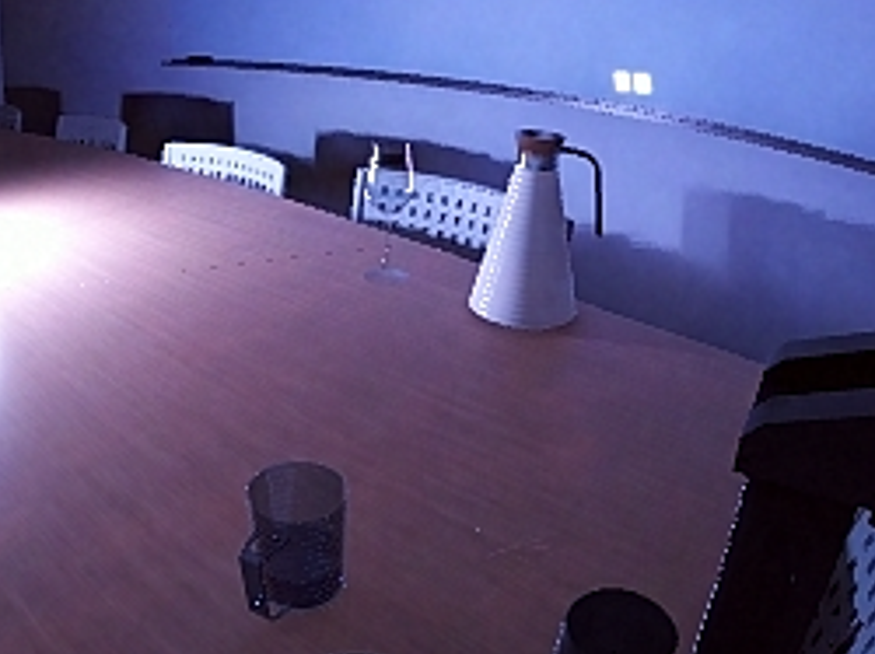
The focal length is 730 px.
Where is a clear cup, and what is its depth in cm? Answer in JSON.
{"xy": [302, 568], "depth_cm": 51.4}
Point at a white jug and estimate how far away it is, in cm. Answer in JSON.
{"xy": [519, 250], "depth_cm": 100.0}
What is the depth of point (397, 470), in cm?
71.6
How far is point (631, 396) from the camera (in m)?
0.855
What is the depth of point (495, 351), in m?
0.959
